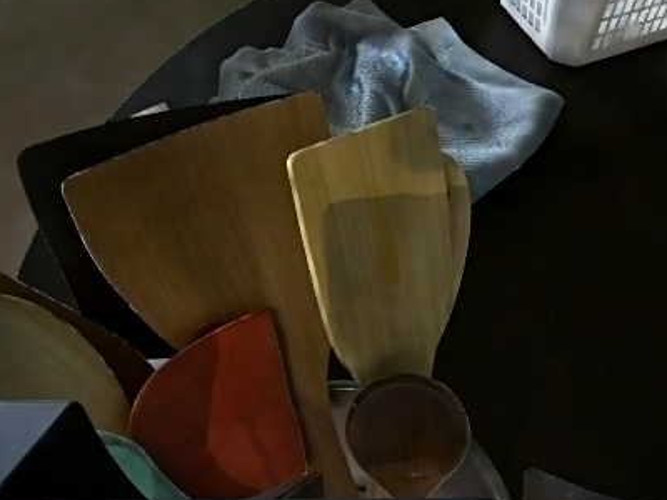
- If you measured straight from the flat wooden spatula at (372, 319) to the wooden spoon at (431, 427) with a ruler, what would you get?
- I'd say 5.3 cm.
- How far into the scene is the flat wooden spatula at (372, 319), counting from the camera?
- 19.4 cm from the camera.
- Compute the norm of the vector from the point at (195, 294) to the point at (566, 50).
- Somewhere around 52.9 cm.
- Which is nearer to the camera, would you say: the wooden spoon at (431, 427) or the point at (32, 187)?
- The point at (32, 187) is nearer.
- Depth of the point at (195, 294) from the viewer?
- Roughly 20.2 cm.
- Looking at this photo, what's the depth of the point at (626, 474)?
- It's 36.6 cm away.
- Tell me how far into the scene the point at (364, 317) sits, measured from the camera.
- Roughly 19.1 cm from the viewpoint.
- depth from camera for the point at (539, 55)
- I'd say 59.9 cm.
